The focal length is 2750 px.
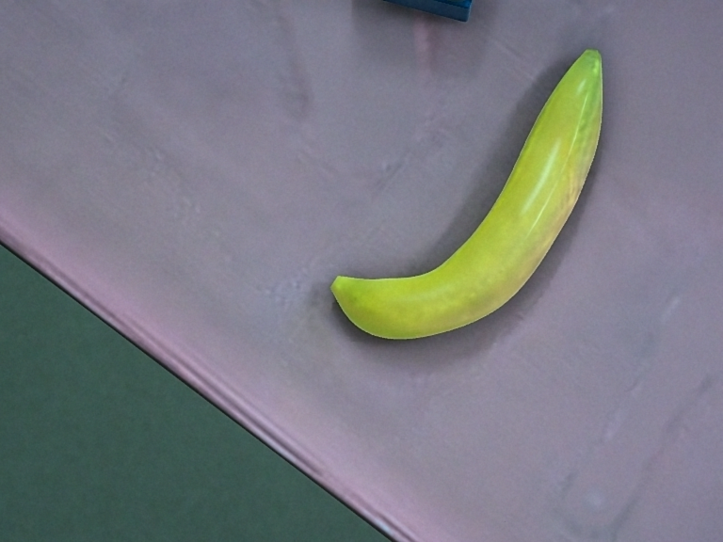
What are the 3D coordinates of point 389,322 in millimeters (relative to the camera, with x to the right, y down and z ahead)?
(14, 27, 1428)

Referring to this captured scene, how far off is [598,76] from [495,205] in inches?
3.45

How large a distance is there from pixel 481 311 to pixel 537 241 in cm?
4.7

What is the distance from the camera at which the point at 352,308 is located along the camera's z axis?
1.435m

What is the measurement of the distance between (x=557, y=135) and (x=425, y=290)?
10.7cm

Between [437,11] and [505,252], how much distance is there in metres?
0.141

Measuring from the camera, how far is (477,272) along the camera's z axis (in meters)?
1.424

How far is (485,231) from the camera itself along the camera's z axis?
1.428 metres

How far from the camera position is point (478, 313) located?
143.3 cm

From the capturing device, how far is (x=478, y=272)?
4.670 ft

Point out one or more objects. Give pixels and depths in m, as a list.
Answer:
- yellow banana (522, 226): 1.423 m

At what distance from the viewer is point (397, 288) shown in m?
1.429

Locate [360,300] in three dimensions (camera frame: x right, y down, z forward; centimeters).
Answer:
(-0.1, 1.5, 143.2)

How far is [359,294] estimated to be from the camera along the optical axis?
4.703ft

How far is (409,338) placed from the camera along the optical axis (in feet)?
4.719
